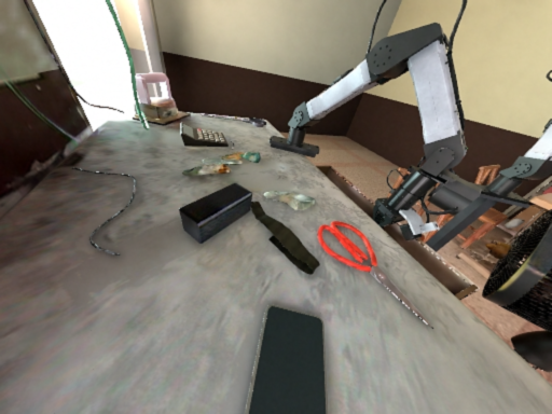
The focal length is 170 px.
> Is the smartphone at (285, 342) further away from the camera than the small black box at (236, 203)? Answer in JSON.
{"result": false}
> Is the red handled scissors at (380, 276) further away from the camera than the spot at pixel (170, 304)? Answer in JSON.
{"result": true}
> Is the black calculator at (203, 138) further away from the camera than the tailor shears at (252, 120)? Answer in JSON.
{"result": false}
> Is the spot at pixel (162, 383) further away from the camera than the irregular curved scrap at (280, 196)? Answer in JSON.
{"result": false}
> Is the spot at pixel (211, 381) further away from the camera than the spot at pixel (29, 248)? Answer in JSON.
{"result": false}
